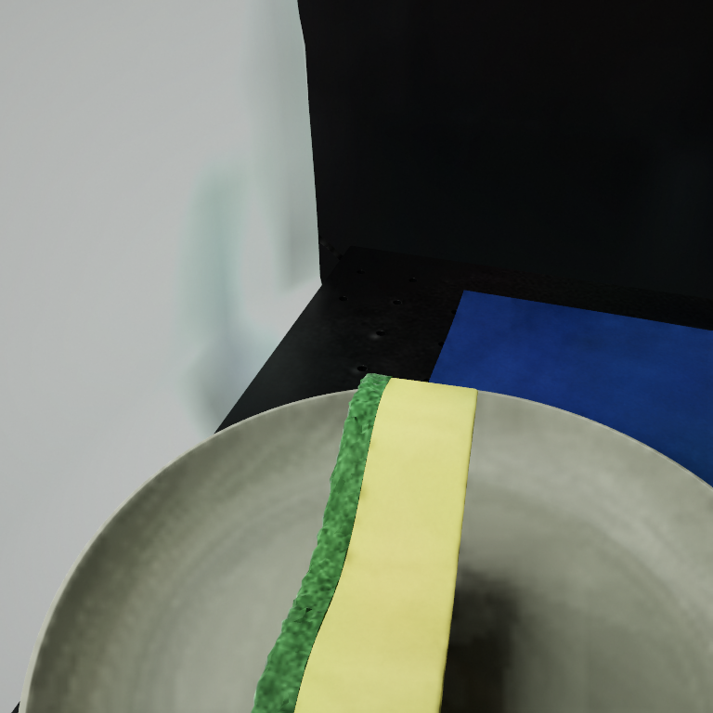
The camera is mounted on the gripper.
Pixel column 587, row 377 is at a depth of 313 mm.
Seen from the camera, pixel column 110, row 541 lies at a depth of 209 mm.
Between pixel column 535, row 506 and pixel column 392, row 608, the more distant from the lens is pixel column 535, row 506.
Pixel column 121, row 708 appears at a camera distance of 186 mm.
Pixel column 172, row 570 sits 221 mm from the camera.
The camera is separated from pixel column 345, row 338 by 342 mm.
